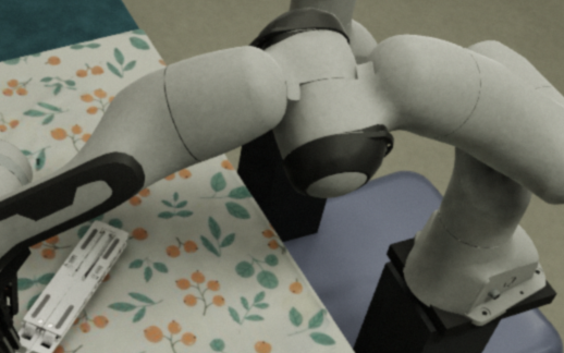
For this image, determine the depth of the spot at column 375, row 132. Answer in a sentence.
Answer:
It's 1.04 metres away.
Give me the range from the camera to the spot at column 354, row 74. Tell me briefly.
Answer:
Depth: 1.07 metres.
Tell me the distance from the viewpoint to the white stand @ column 58, row 297. Answer in a sentence.
Answer:
It's 1.35 metres away.
need distance the spot at column 225, row 194 to the white stand @ column 58, row 297
Tell me briefly.
Answer:
roughly 0.36 metres
What is the Euclidean distance between the spot at column 215, row 247 and the spot at column 455, row 333? Answer in a sentence.
Answer:
I get 0.39 metres.
Am I right that the spot at column 225, row 194 is closer to the camera than the spot at column 332, row 242, or not?
Answer:
Yes.
Along the viewing direction, how far away is the spot at column 455, row 333? Answer in a sentence.
Answer:
I'd estimate 1.46 metres.
how far the spot at column 354, row 74 from the spot at column 81, row 276
Tell me briefly.
Answer:
Close to 0.55 metres.
